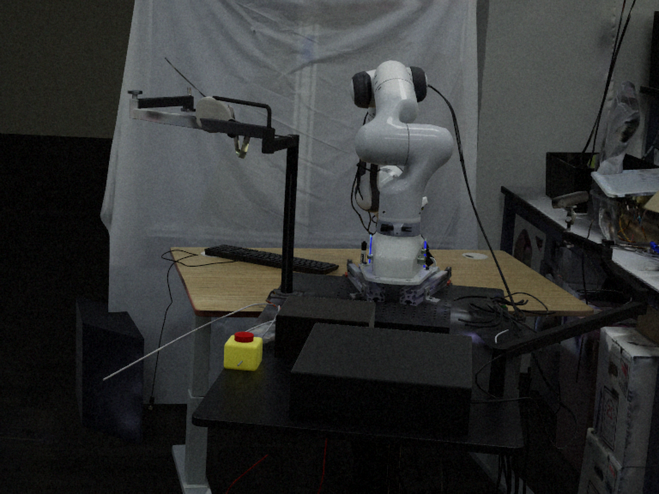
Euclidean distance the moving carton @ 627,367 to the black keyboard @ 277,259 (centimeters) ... 116
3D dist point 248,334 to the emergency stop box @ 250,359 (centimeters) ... 5
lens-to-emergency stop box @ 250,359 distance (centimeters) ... 234
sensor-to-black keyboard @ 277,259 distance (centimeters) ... 374
